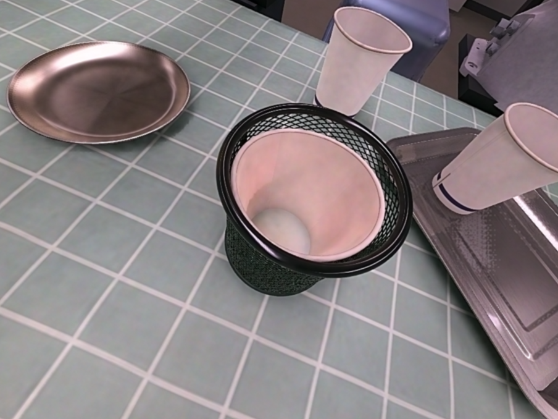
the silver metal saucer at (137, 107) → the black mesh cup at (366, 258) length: 23.9 centimeters
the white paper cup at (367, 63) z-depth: 19.7 centimeters
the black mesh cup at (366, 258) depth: 9.1 centimeters
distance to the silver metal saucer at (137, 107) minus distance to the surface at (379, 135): -5.3 centimeters
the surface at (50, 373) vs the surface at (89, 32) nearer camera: the surface at (50, 373)
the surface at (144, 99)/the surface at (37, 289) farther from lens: the surface at (144, 99)
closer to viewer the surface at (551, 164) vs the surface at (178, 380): the surface at (178, 380)
